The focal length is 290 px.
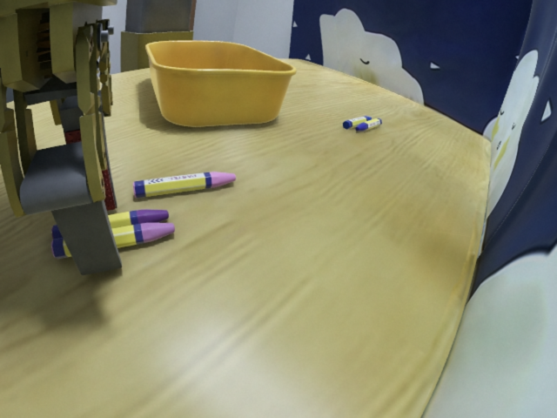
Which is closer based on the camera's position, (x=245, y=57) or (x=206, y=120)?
(x=206, y=120)

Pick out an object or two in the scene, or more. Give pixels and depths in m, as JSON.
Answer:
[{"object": "yellow plastic tray", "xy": [187, 89], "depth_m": 0.245}]

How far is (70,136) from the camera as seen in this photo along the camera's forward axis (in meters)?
0.12

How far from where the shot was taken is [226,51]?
43.3cm

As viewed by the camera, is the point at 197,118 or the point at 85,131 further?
the point at 197,118

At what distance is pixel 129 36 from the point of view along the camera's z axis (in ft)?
1.66

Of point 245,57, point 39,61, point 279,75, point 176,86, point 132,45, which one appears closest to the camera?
point 39,61

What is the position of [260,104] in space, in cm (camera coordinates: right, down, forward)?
(-1.9, -11.1, 29.0)

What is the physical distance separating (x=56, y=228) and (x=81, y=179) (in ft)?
0.31

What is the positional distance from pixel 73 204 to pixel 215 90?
8.41 inches

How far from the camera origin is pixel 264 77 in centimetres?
26.7

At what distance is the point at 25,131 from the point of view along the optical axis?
0.230 feet

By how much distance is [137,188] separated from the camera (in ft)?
0.58

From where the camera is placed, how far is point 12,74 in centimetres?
4.9

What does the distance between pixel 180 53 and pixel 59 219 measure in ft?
1.35

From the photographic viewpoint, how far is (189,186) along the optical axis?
0.19 meters

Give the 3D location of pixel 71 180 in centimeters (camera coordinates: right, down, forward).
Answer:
(-6.3, -0.9, 7.1)
